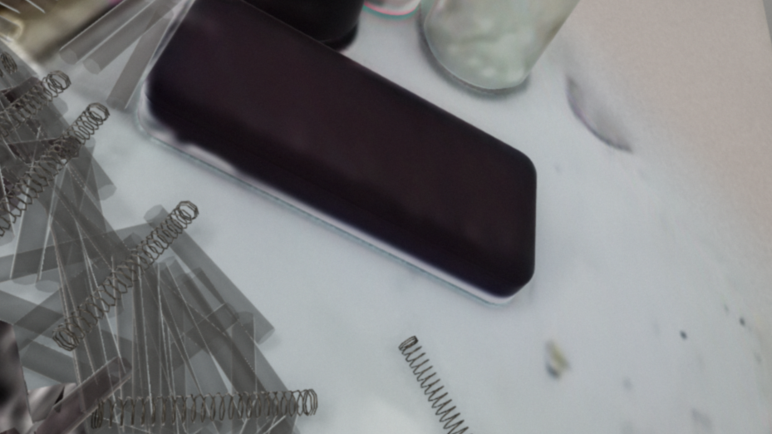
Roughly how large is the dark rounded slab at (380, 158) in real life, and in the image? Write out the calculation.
Physical size ≈ 15.8 cm
Edges: (163, 50), (535, 236)
Size in the image = √((535 - 163)² + (236 - 50)²) = 416 px
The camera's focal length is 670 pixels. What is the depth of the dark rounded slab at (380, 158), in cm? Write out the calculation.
Distance = focal length × physical size / size in the image = 670 × 15.8 / 416 = 25.4 cm
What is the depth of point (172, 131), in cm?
24.1
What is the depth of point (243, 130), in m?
0.24
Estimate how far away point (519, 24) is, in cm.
31.2
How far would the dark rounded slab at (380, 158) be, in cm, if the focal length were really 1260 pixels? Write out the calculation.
Distance = focal length × physical size / size in the image = 1260 × 15.8 / 416 = 47.9 cm
